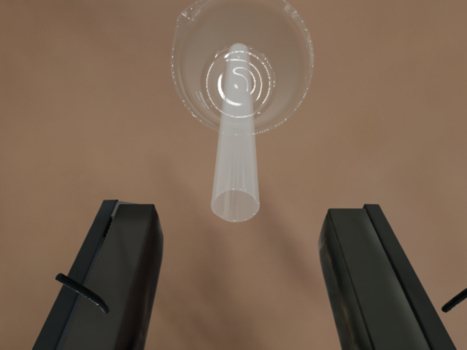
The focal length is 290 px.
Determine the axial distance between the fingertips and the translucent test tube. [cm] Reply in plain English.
4.5 cm along the approach axis.

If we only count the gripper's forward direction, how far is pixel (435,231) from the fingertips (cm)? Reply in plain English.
11.5 cm more.

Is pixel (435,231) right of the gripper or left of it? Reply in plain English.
From what I can see, right.

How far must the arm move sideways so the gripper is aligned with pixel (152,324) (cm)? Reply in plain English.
My estimate is 8.7 cm to the left.

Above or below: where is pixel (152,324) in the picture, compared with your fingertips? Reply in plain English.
In the picture, pixel (152,324) is below the fingertips.

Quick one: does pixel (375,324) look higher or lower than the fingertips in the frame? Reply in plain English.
Pixel (375,324) is lower in the frame.

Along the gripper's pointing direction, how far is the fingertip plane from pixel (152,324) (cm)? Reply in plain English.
Roughly 6.5 cm ahead of the tips.

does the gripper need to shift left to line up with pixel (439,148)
No.

